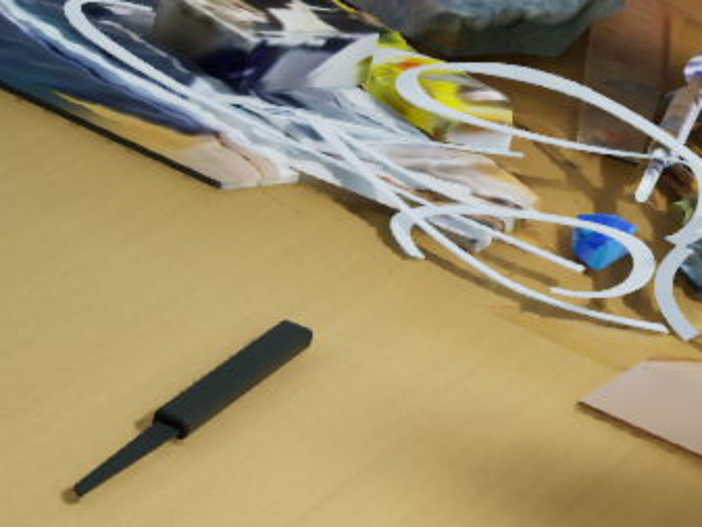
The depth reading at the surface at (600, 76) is 45 inches.
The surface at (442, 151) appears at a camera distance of 42 inches.
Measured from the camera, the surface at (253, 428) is 35 inches away.
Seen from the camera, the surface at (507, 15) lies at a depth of 45 inches.
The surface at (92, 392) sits 35 inches from the camera.
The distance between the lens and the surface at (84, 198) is 39 inches.
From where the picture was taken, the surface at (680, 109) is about 43 inches away.
